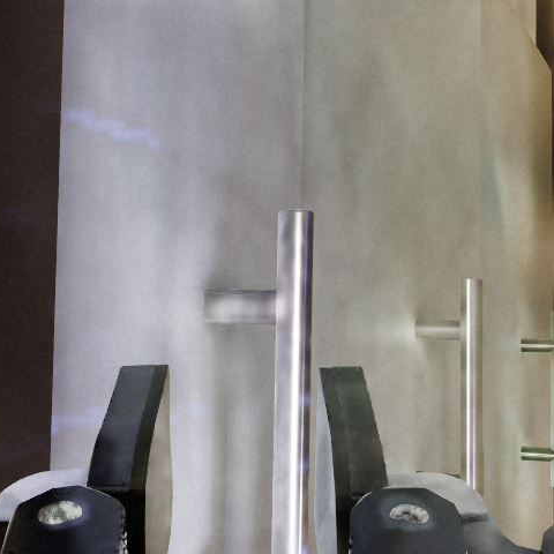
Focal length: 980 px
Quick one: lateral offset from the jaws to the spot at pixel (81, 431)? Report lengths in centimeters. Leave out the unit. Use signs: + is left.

+3.9

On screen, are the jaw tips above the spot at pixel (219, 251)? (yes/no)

no

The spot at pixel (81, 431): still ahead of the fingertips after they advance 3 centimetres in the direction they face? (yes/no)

yes

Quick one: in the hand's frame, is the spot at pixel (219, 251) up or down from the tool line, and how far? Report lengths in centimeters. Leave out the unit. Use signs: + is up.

-2.0

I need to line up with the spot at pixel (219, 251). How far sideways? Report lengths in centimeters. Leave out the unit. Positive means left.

+0.9

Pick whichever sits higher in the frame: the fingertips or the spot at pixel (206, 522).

the fingertips

